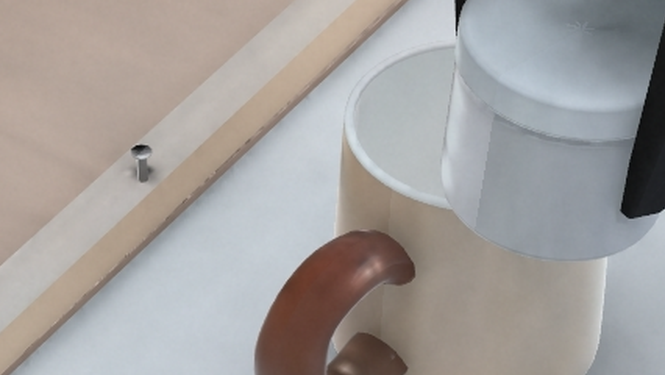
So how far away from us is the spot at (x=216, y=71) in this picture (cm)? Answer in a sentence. From where the picture was taken, the spot at (x=216, y=71) is about 80.8 centimetres away.
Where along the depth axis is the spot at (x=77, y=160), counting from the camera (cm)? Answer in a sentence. Looking through the camera, the spot at (x=77, y=160) is about 76.7 centimetres away.
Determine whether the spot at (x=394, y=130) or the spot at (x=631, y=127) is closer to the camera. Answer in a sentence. Depth-wise, of the spot at (x=394, y=130) and the spot at (x=631, y=127), the nearer is the spot at (x=631, y=127).
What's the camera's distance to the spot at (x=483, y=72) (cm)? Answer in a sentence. Looking through the camera, the spot at (x=483, y=72) is about 51.8 centimetres away.
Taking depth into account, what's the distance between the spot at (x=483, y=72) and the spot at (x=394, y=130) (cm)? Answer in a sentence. The Euclidean distance from the spot at (x=483, y=72) to the spot at (x=394, y=130) measures 17.4 centimetres.
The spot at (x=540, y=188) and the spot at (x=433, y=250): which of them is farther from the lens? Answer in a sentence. Between the spot at (x=540, y=188) and the spot at (x=433, y=250), the greater distance from the camera belongs to the spot at (x=433, y=250).
